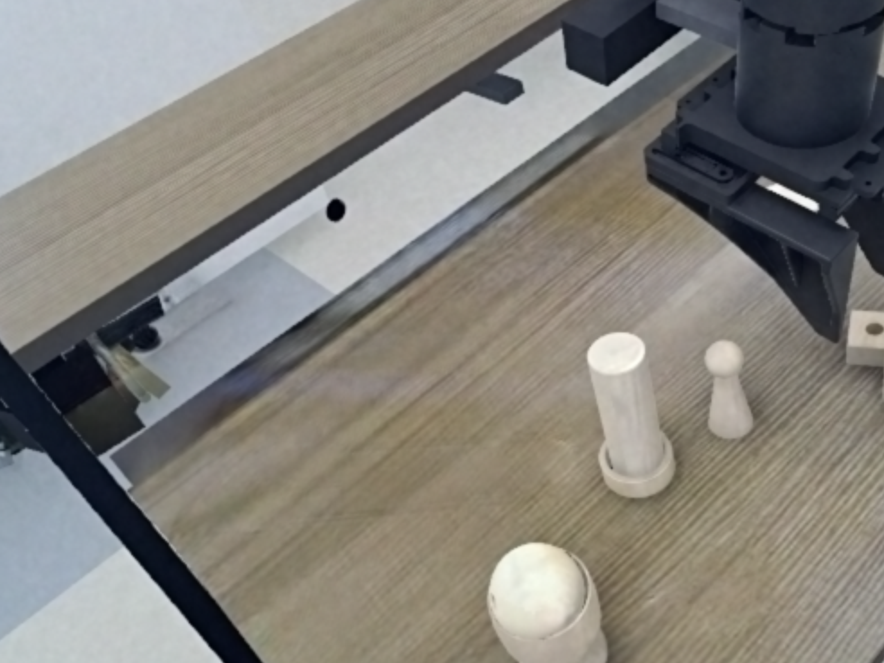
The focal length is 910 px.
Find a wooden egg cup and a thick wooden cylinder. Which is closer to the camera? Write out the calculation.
Wooden egg cup: pixel (584, 649), depth: about 39.2 cm
Thick wooden cylinder: pixel (624, 399), depth: about 44.1 cm
Compare the depths: 39.2 < 44.1
Answer: wooden egg cup
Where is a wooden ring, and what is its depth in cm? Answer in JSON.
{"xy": [665, 471], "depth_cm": 47.9}
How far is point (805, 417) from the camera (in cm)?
50.1
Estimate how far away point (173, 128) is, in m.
0.628
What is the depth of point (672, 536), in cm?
46.4
